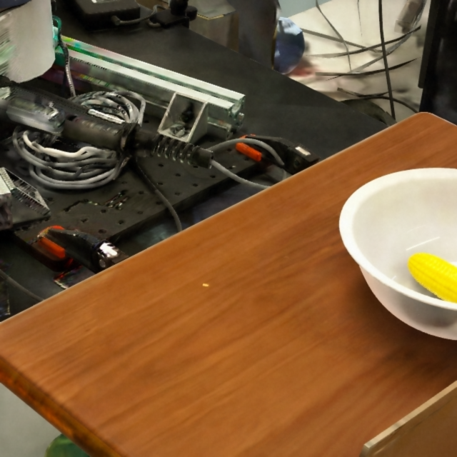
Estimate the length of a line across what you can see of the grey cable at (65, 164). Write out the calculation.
Actual size: about 10.0 cm
Edge pixels: (17, 151), (114, 177)
Apparent size = sqrt((114 - 17)^2 + (177 - 151)^2) = 100 px
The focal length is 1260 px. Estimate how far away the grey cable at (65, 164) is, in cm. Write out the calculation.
Distance = focal length * actual size / apparent size = 1260 * 10.0 / 100 = 126.0 cm
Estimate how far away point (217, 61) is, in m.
1.530
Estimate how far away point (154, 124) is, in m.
1.370
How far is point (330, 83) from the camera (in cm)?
306.7
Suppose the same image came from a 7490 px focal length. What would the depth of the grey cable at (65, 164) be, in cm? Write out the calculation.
Distance = focal length * actual size / apparent size = 7490 * 10.0 / 100 = 749.0 cm
